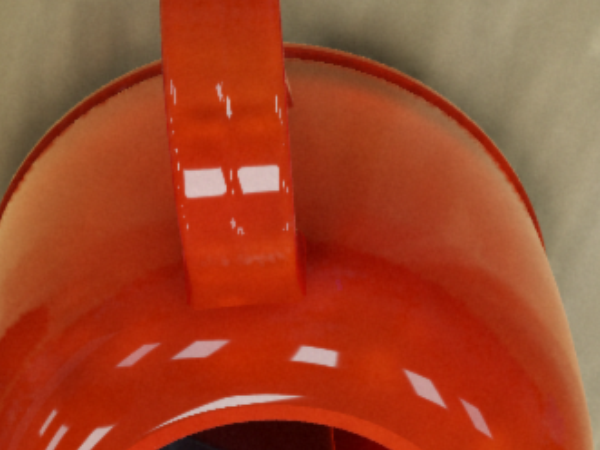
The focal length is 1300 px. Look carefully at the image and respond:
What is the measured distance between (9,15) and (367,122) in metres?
0.071

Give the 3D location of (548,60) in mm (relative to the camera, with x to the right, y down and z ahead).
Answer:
(45, -30, 241)

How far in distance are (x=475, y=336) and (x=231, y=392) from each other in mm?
34

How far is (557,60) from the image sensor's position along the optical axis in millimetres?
241

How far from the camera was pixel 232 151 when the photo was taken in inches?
5.97

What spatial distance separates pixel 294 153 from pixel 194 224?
41 mm

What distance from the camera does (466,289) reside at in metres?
0.180

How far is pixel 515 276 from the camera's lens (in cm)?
19.3

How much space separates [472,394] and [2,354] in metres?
0.066

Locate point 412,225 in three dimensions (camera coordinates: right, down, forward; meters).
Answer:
(0.016, 0.000, 0.184)

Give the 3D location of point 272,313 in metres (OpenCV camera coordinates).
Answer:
(-0.004, 0.012, 0.170)

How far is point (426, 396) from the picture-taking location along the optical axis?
172mm

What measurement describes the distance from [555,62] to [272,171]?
10.5 cm

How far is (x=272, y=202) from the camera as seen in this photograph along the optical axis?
155 millimetres

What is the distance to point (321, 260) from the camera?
0.571ft

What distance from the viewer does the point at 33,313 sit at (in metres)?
0.181

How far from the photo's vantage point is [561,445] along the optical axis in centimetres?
18.4
